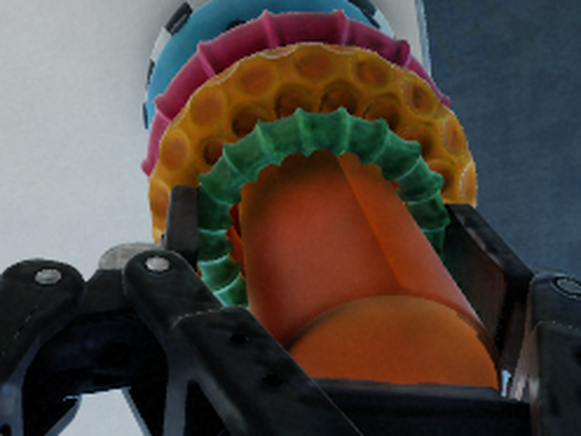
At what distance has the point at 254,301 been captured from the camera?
132 millimetres

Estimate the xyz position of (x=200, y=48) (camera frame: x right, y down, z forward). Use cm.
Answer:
(-2.6, -4.9, 18.5)

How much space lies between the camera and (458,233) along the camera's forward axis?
162mm

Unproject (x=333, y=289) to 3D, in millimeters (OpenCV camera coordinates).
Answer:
(6, 11, 112)

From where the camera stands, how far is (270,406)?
0.085 meters

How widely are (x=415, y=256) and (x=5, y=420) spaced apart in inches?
2.77

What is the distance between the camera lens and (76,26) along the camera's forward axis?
26.6cm

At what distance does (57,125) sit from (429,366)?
220mm

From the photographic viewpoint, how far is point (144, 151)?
11.60 inches

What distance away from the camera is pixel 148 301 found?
0.110m

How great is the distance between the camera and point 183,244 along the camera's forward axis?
0.131 m

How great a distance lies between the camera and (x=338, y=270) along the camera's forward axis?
0.116 metres

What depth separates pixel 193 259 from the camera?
129 millimetres

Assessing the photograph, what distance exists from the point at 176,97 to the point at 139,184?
12.2 cm

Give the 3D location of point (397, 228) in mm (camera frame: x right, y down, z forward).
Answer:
(19, 1, 131)
